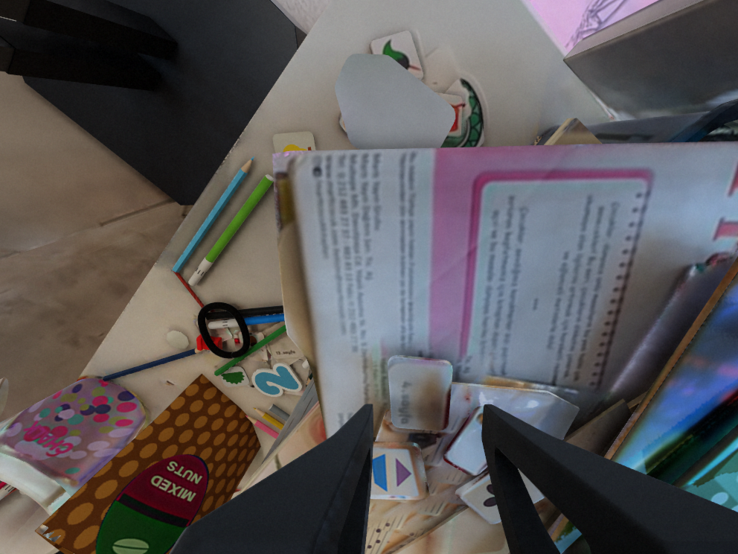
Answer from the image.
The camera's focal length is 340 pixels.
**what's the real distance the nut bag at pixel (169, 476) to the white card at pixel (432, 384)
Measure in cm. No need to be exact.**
38cm

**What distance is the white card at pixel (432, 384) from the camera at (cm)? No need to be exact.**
13cm

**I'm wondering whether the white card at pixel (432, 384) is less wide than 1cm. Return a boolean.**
False

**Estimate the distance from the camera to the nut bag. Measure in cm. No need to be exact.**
36cm

